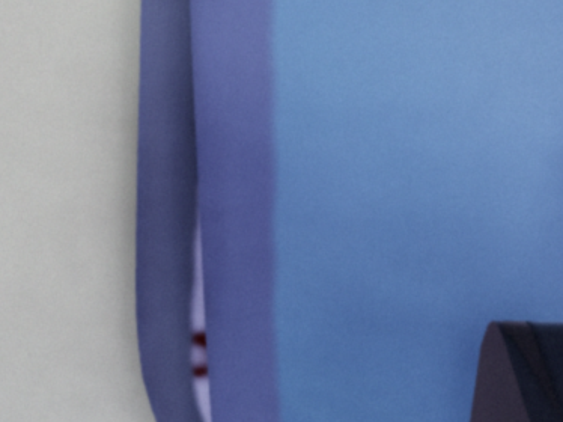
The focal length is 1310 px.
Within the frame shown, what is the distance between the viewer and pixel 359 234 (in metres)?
0.139

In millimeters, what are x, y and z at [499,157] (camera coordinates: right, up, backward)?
(21, 5, -129)

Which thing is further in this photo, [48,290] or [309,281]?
[48,290]

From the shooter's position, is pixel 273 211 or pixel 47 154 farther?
pixel 47 154

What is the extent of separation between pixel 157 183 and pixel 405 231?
32 millimetres

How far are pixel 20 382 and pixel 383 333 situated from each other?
6.4 cm

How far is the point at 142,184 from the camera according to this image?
15.4cm

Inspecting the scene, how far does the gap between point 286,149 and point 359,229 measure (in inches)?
0.45

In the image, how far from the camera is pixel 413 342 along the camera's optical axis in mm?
144

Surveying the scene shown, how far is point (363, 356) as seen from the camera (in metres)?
0.147

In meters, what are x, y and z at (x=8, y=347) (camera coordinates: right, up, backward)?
(-0.038, -0.019, -0.182)

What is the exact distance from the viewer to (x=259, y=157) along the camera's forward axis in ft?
0.455

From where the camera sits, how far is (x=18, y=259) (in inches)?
6.80

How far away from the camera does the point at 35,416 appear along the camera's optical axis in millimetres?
187

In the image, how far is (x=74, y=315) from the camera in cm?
17.4

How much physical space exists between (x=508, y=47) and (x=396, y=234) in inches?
0.96

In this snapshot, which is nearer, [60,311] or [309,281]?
[309,281]

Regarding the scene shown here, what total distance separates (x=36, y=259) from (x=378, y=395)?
0.051 m

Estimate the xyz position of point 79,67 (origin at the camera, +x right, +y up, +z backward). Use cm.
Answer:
(-2.4, 1.7, -15.4)

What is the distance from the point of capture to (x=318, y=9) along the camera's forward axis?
0.128 meters
